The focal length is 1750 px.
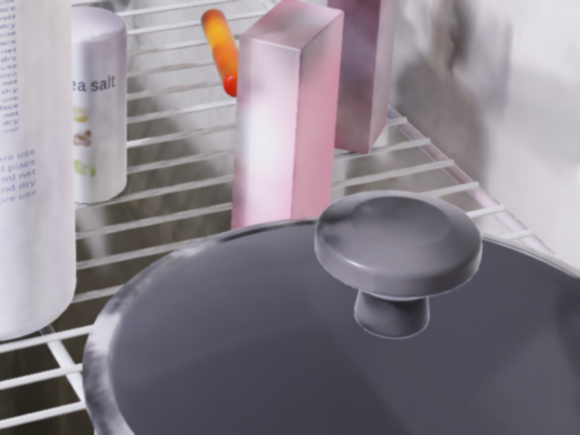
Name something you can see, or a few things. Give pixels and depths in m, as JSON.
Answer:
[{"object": "pink box", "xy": [281, 142], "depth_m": 0.779}]

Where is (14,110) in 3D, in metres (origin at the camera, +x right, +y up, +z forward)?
(-0.110, 0.043, 0.699)

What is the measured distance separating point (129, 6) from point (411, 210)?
0.846 m

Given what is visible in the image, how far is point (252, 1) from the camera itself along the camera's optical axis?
113.0cm

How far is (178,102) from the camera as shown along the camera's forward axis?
50.54 inches

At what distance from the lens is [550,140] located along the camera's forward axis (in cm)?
84.2

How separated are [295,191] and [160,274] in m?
0.217

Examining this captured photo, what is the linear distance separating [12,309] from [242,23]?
17.62 inches

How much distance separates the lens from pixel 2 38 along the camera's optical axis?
680mm

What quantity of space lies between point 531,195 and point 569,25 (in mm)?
97

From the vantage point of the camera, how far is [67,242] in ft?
2.482

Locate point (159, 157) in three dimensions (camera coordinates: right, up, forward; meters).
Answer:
(-0.100, 0.046, 1.341)

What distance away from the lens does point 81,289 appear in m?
1.591

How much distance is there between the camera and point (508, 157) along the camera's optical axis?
879 mm

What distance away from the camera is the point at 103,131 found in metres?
0.841

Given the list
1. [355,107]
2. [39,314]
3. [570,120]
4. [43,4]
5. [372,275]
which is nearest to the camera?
[372,275]

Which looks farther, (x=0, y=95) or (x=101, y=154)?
(x=101, y=154)

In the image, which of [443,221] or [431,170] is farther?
[431,170]
